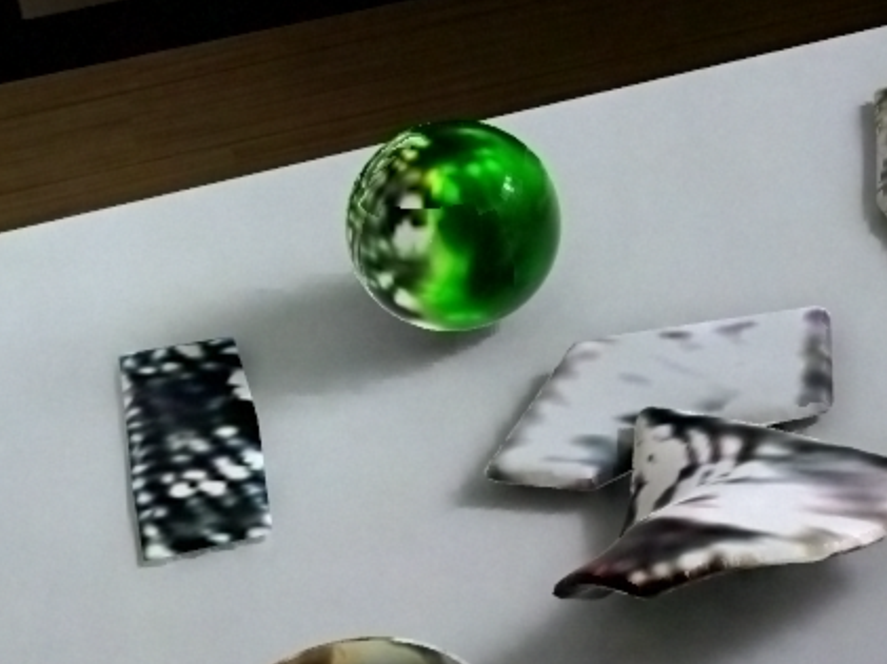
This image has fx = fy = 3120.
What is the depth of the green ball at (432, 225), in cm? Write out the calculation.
Physical size ≈ 6.4 cm
Edges: (345, 225), (562, 225)
Size in the image = 562 - 345 = 217 px
Distance = focal length · physical size / size in the image = 3120 · 6.4 / 217 = 92.0 cm
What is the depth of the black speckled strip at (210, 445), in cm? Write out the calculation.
Physical size ≈ 3.9 cm
Edges: (129, 457), (260, 438)
Size in the image = √((260 - 129)² + (457 - 438)²) = 132 px
Distance = focal length · physical size / size in the image = 3120 · 3.9 / 132 = 92.2 cm
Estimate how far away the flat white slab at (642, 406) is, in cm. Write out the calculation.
Physical size ≈ 8.9 cm
Edges: (514, 427), (832, 376)
Size in the image = √((832 - 514)² + (427 - 376)²) = 322 px
Distance = focal length · physical size / size in the image = 3120 · 8.9 / 322 = 86.2 cm
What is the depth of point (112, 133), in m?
2.711
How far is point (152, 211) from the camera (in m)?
1.049
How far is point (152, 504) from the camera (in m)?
0.894
